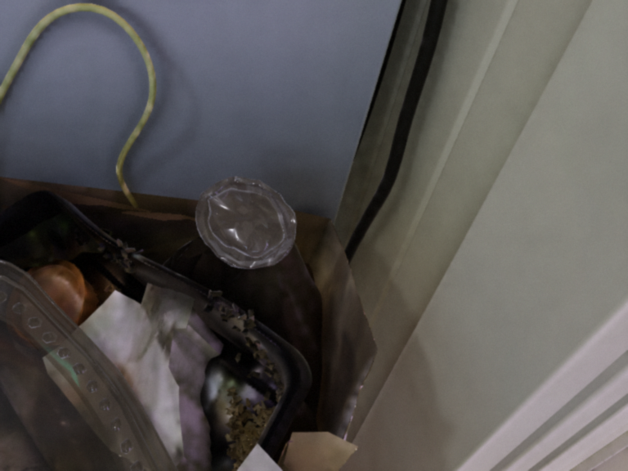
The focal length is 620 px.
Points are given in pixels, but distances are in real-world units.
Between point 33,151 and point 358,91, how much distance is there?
18.4 centimetres

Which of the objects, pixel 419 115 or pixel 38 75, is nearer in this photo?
pixel 38 75

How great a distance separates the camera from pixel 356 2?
0.312m

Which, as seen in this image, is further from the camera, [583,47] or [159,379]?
[159,379]

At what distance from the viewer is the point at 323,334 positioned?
39.8 centimetres

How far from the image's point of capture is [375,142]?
18.91 inches

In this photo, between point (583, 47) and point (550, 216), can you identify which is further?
point (550, 216)

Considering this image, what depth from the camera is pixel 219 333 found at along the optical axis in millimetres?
332

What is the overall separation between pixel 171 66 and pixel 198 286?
0.374 feet

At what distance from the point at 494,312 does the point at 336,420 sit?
10.1 cm

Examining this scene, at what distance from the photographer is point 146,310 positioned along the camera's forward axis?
323 mm

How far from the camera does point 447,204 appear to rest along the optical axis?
1.253ft

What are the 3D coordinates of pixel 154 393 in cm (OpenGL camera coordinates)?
(-7.7, -7.6, -29.8)

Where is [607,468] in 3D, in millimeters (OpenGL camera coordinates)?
(199, -158, -423)

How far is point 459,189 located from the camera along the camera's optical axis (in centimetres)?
36.6

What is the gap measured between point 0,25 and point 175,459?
0.698ft

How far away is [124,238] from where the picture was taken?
410 mm
